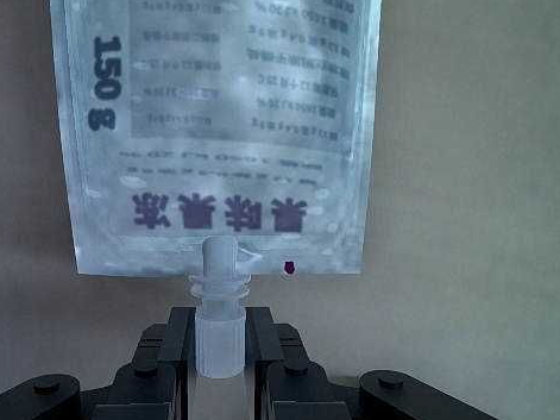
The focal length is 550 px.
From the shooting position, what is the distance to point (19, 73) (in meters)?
0.171

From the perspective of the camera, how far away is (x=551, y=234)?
0.201m

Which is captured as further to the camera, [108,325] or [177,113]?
[108,325]

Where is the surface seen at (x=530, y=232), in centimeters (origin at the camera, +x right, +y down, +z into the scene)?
(8.8, 0.8, 20.0)

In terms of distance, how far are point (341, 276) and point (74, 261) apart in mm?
93

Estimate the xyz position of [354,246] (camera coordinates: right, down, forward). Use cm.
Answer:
(2.1, 1.0, 15.6)

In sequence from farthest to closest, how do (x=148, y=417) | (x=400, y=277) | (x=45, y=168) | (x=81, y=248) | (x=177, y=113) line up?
(x=400, y=277) > (x=45, y=168) > (x=81, y=248) > (x=177, y=113) > (x=148, y=417)

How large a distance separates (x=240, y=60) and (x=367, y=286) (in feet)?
0.336

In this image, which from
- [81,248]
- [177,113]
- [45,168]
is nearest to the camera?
[177,113]

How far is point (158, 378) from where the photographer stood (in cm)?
10.8

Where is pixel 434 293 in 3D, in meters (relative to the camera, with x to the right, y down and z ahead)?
(0.055, 0.030, 0.200)

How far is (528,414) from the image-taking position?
0.700 ft

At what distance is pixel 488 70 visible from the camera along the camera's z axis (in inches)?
7.41

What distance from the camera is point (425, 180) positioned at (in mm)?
193

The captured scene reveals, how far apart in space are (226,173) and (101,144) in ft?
0.105

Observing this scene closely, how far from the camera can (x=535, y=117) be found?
19.3 cm

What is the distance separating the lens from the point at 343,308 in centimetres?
19.8

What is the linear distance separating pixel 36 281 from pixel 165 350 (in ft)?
0.275

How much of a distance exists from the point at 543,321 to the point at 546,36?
0.100m

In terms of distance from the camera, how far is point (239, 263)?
0.148 meters

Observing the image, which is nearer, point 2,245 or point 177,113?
point 177,113

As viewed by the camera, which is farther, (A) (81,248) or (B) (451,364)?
(B) (451,364)
